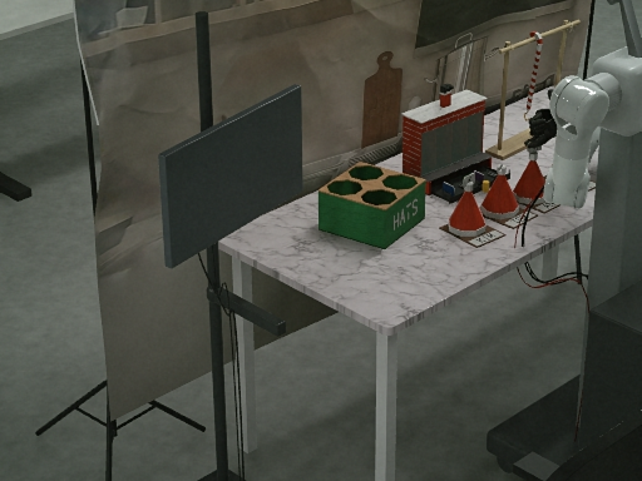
A straight line from the white lid at (439,110) to the candy cane at (529,100) would be 0.4 m long.
The wooden rack at (509,149) lies at roughly 5.0 m from the camera.
In camera coordinates, the hat carton at (378,207) has a depth of 4.4 m.
The kim mat at (487,234) is at a depth of 4.5 m.
